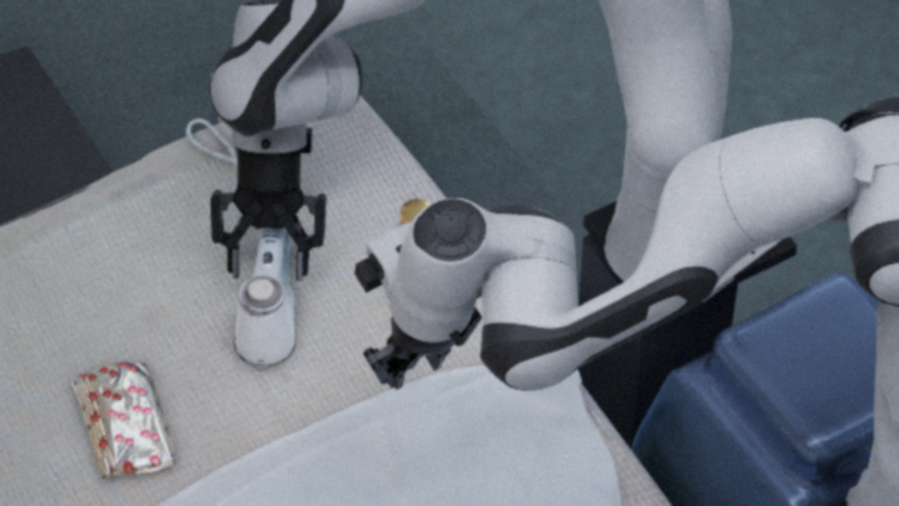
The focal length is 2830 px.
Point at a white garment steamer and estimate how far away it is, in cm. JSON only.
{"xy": [257, 342], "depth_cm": 336.0}
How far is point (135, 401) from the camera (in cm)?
335.0
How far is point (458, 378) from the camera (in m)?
3.383
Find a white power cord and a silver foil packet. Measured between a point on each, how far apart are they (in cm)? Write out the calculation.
White power cord: at (224, 141), depth ≈ 358.8 cm
Silver foil packet: at (114, 406), depth ≈ 334.3 cm
Offset across the image ≈ 34.1 cm
Depth offset = 358.8 - 334.3 = 24.5 cm
Distance = sqrt(offset across the image^2 + depth offset^2) = sqrt(34.1^2 + 24.5^2) = 42.0 cm
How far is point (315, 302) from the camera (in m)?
3.452
